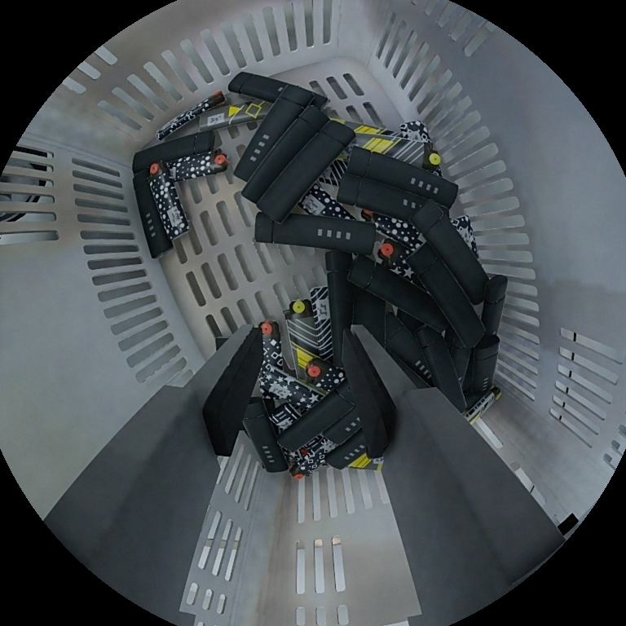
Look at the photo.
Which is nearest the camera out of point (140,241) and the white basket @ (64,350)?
the white basket @ (64,350)
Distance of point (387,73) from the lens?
11.1 centimeters
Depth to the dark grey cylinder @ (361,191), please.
13.5 centimeters
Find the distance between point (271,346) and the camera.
17.0 centimeters
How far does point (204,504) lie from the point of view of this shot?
2.8 centimeters
